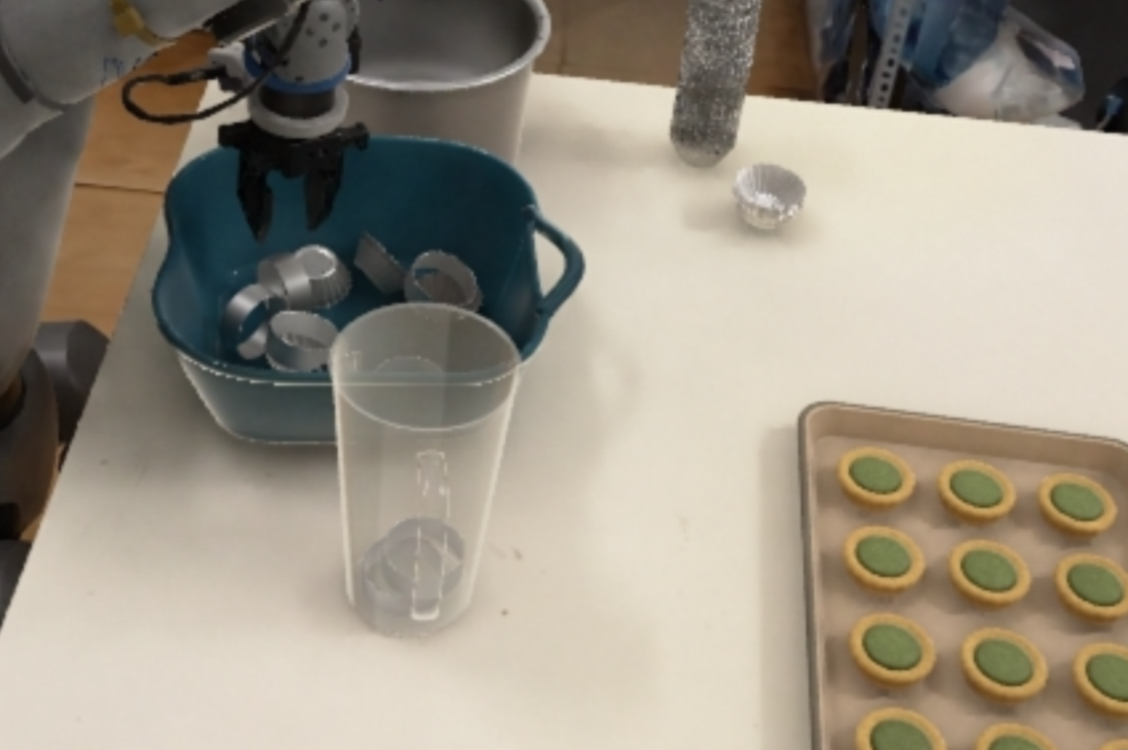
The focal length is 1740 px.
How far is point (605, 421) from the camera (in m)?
1.152
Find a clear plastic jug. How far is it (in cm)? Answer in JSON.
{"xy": [416, 458], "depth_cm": 89.2}
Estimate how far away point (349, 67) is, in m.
1.083
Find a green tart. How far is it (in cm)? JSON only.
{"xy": [1097, 575], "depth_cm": 105.2}
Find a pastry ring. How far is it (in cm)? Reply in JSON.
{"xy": [251, 349], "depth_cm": 117.1}
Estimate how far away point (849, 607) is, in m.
1.037
